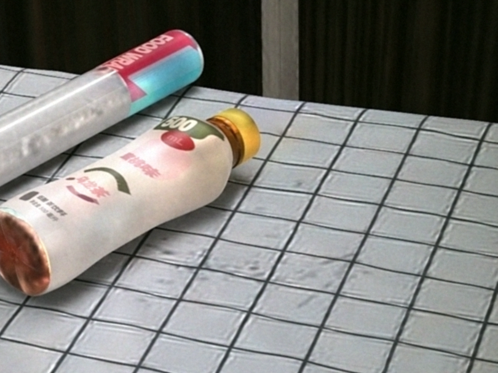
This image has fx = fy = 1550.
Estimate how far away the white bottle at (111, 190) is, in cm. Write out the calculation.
Physical span ≈ 5.8 cm
Endpoints: (97, 161), (136, 237)
Span in pixels = √((136 - 97)² + (237 - 161)²) = 85 px
Depth = focal length · physical span / span in pixels = 1550 · 5.8 / 85 = 105.8 cm
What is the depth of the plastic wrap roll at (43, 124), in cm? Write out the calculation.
Physical span ≈ 4.6 cm
Endpoints: (31, 99), (58, 154)
Span in pixels = √((58 - 31)² + (154 - 99)²) = 61 px
Depth = focal length · physical span / span in pixels = 1550 · 4.6 / 61 = 116.9 cm
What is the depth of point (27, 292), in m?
1.01
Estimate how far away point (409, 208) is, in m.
1.10
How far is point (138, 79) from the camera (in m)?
1.20
